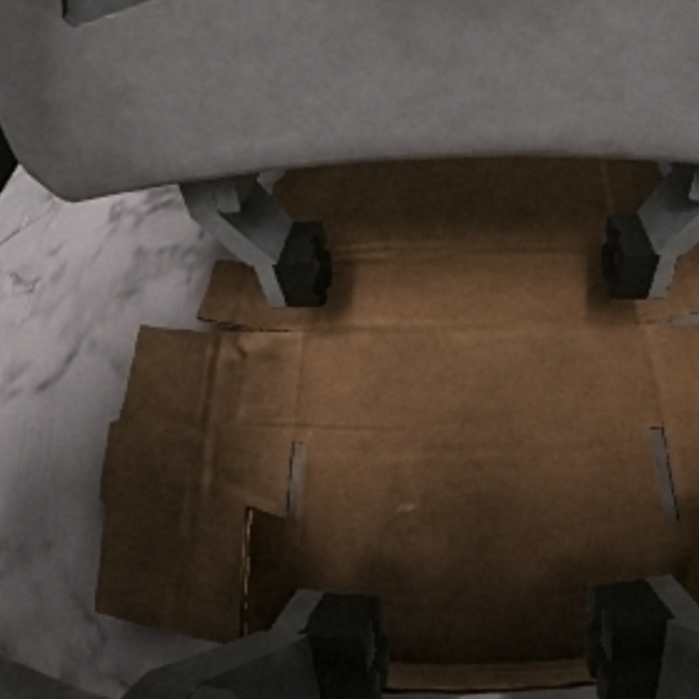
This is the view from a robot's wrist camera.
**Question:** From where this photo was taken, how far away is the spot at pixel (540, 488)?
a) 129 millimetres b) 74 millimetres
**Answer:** a

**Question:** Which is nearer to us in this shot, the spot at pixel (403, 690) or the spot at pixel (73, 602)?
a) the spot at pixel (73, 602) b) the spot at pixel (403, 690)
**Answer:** b

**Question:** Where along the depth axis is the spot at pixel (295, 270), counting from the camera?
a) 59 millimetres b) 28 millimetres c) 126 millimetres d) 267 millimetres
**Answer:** c

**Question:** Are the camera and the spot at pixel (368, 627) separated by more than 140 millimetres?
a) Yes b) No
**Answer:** b

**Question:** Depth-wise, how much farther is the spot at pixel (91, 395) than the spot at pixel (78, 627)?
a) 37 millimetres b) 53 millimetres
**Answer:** a

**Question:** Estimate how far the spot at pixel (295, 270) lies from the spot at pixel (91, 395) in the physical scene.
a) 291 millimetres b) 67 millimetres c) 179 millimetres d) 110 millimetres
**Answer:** d

